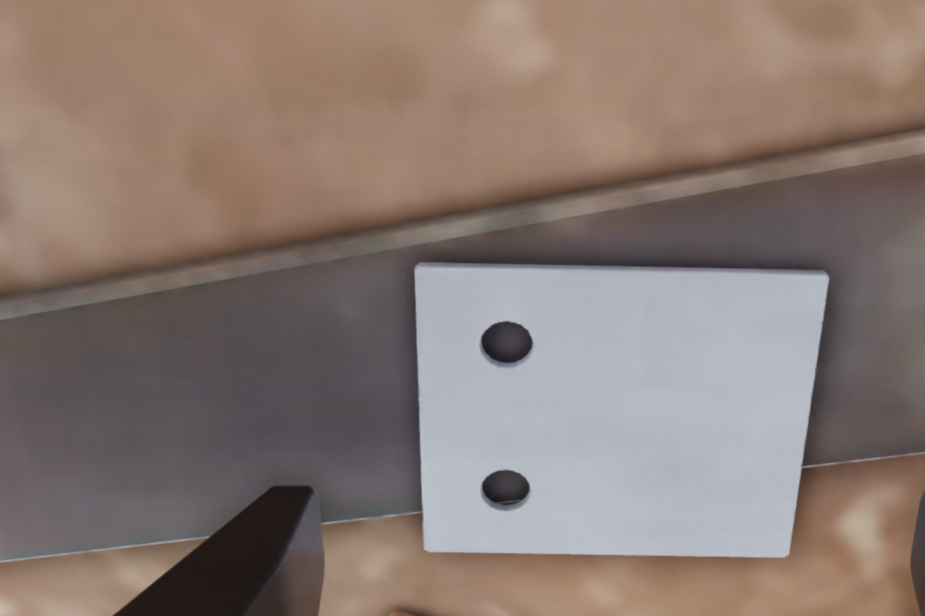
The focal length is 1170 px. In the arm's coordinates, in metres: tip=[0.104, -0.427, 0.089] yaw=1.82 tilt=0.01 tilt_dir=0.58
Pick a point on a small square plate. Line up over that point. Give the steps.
Small square plate: pixel (702, 379)
Where the gripper would land: (608, 432)
Offset right in the image ≈ 0.010 m
Offset up in the image ≈ 0.007 m
Image right, in the arm's axes = (cos(yaw), sin(yaw)) = (cos(1.82), sin(1.82)) = (-0.247, 0.969)
Image up, in the arm's axes = (-sin(yaw), cos(yaw)) = (-0.969, -0.247)
Move = offset right × image right + offset up × image up = 0.010 × (-0.247, 0.969) + 0.007 × (-0.969, -0.247) = (-0.009, 0.008) m
Goal = tip + move = (0.104, -0.427) + (-0.009, 0.008) = (0.095, -0.419) m
Distance to move = √((-0.009)² + 0.008²) = 0.012 m
Lined up to begin with (within 0.02 m)? 0.012 < 0.02, so yes
